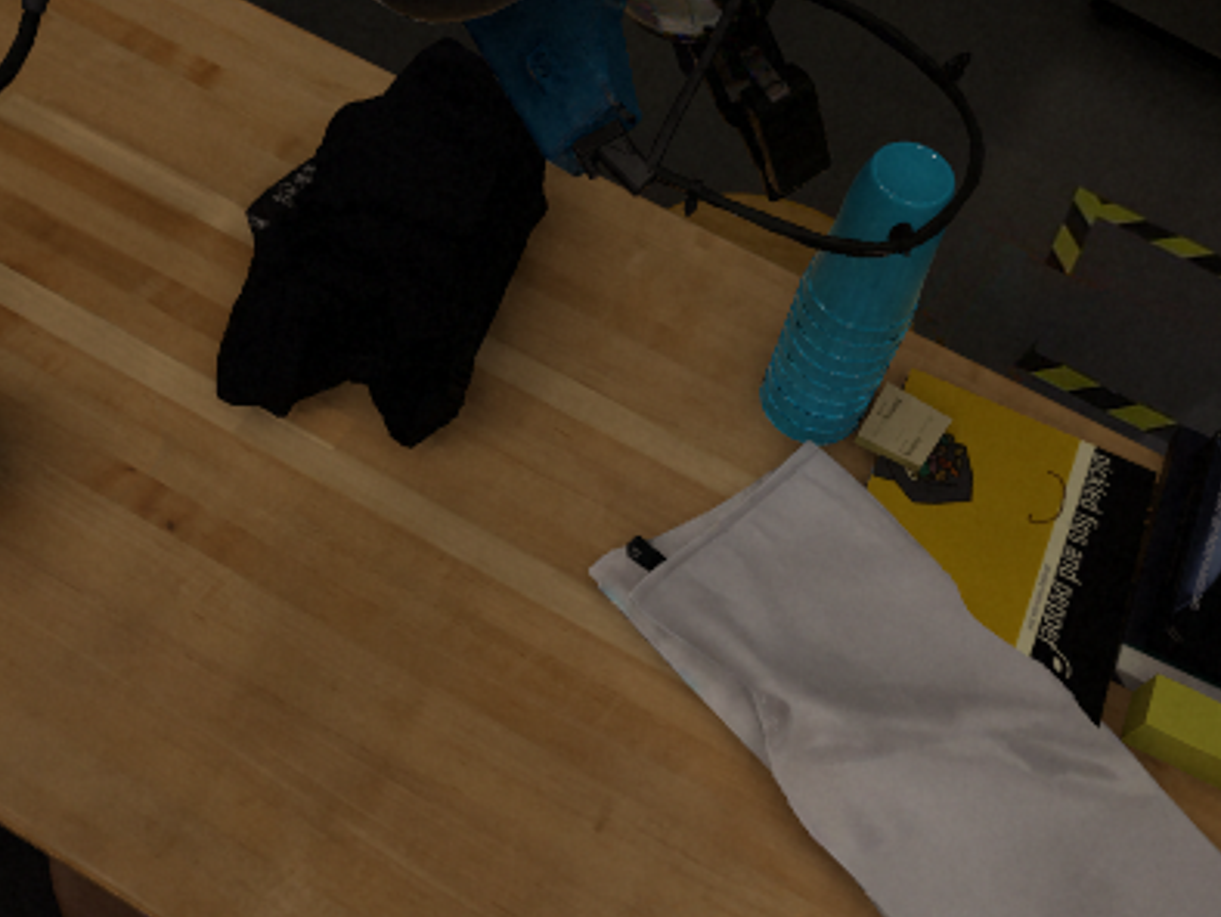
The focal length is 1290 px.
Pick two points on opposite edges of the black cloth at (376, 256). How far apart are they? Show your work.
Actual span ≈ 26.2 cm
Endpoints: (318, 392), (465, 49)
Span in the image = √((465 - 318)² + (392 - 49)²) = 373 px
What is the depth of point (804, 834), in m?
0.756
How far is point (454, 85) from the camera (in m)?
0.892
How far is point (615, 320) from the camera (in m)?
0.932
